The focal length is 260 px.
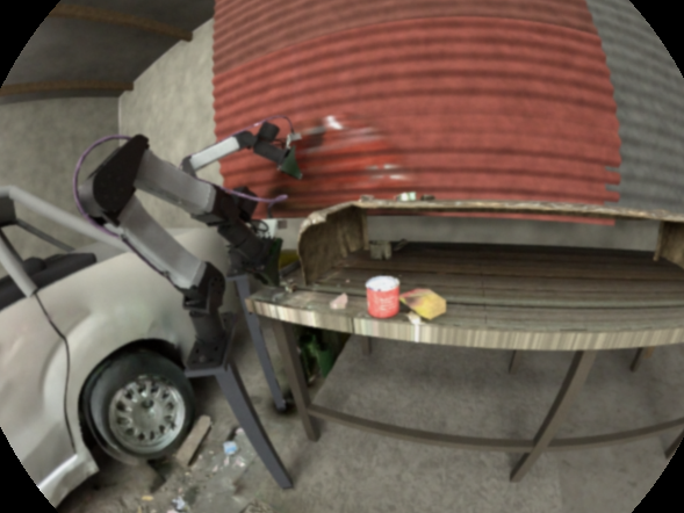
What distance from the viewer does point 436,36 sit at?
2.257 feet

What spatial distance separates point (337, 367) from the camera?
4.206ft

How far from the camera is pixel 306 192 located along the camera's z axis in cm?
109.1

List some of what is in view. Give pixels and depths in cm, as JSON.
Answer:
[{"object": "long weathered brown slab", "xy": [328, 225], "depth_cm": 80.8}, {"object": "flat yellow slab", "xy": [422, 298], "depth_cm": 58.5}]

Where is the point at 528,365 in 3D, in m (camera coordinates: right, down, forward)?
(0.957, 0.556, 1.039)

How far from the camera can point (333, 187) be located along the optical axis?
3.407 ft

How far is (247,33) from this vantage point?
923 millimetres

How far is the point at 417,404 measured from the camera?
986 millimetres

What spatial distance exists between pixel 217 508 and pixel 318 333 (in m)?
1.039

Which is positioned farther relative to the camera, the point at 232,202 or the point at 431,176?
the point at 431,176

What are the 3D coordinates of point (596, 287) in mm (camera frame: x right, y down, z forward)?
(685, 82, 474)

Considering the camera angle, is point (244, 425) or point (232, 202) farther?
point (244, 425)

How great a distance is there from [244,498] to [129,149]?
115.8 centimetres

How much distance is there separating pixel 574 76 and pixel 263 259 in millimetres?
1241

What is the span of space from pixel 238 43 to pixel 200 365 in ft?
4.563

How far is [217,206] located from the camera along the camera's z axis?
1.525 ft

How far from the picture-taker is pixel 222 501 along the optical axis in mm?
637
